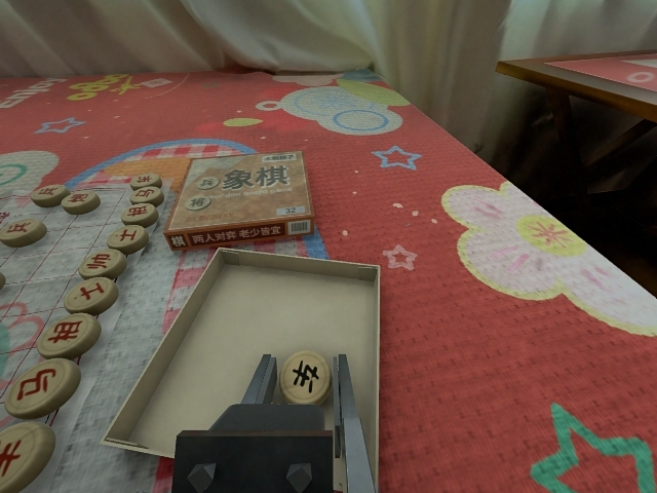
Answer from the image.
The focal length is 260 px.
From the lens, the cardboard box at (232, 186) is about 10.0 inches away.
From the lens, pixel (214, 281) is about 7.6 inches away.
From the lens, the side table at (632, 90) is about 20.6 inches away.
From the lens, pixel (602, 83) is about 22.0 inches away.
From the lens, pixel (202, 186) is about 10.0 inches away.
